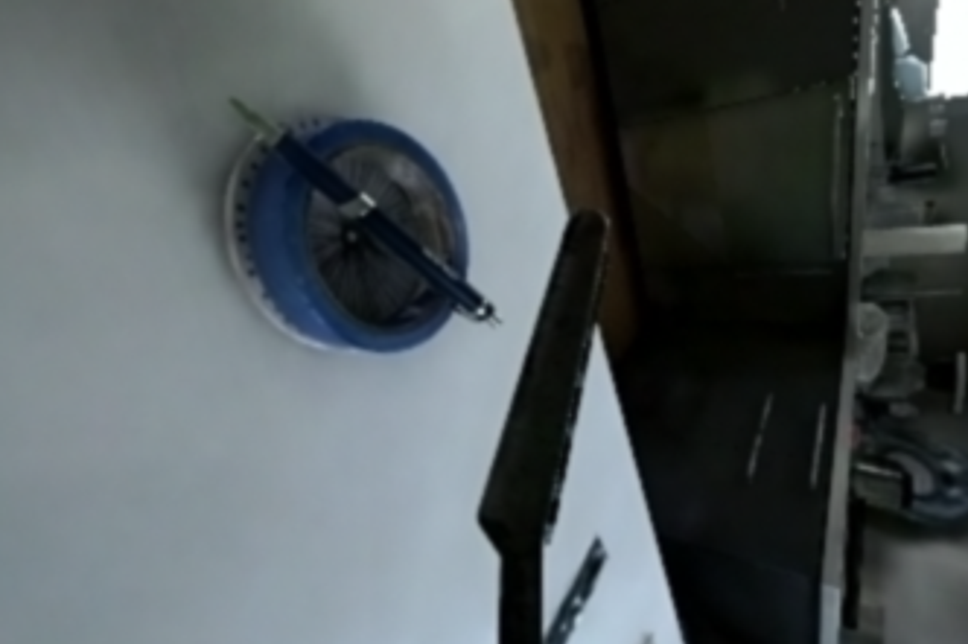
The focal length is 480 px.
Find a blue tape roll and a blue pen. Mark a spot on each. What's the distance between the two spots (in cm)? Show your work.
Blue tape roll: at (313, 316), depth ≈ 18.0 cm
Blue pen: at (342, 190), depth ≈ 17.4 cm
Gap in the image plane ≈ 4.6 cm
Depth gap = 18.0 − 17.4 = 0.6 cm
Total distance = √(gap in the image plane² + depth gap²) = √(4.6² + 0.6²) = 4.6 cm
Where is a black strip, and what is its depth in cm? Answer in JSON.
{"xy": [561, 625], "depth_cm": 40.0}
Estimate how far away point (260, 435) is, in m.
0.196
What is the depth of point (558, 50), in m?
1.685
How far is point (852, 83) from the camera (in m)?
1.464
